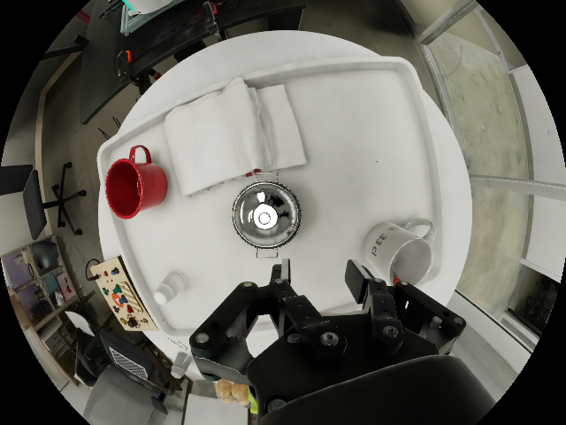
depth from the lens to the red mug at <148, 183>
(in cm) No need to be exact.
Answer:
24
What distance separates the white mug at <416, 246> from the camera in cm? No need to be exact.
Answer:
26
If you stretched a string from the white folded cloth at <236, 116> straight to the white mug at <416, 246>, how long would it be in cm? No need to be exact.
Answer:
34
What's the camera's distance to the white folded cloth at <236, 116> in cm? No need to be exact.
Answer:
25
